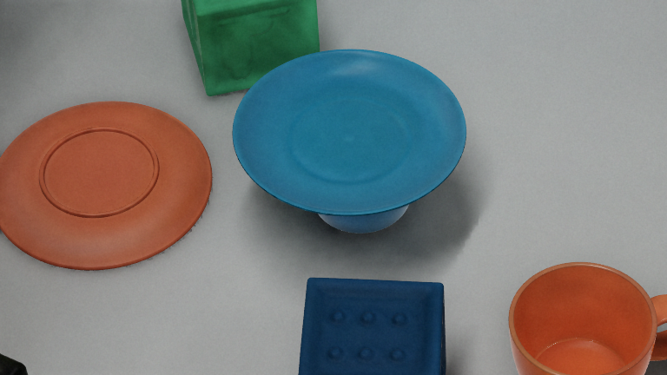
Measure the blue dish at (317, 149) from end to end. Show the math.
Actual span ≈ 9.8 cm
Edge pixels: (232, 138), (466, 126)
Apparent span = √((466 − 232)² + (138 − 126)²) = 234 px
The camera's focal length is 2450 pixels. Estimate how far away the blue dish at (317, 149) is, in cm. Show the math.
Distance = focal length × actual span / apparent span = 2450 × 9.8 / 234 = 102.6 cm
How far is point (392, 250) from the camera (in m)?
1.047
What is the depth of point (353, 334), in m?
0.954
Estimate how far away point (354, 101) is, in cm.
104.4
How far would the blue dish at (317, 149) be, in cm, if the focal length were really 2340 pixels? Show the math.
Distance = focal length × actual span / apparent span = 2340 × 9.8 / 234 = 98.0 cm
